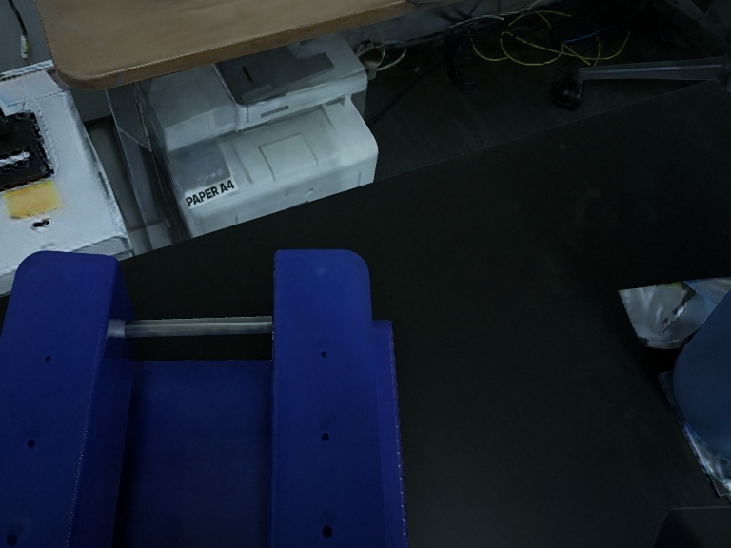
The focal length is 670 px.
Of the point at <18, 467> and the point at <627, 99>, the more distant from the viewpoint is the point at <627, 99>.
The real-world distance between the point at <627, 99> and the point at <16, 456> is approximately 182.1 centimetres.
The z-distance from the camera to the point at <585, 431> is 25.5 centimetres.
Measured from the camera, the farther of the point at <583, 414> and the point at <476, 129> is the point at <476, 129>.
The camera depth at the point at <16, 456> is 15.0 centimetres.
The point at <354, 142> sits 131.9 centimetres from the camera.
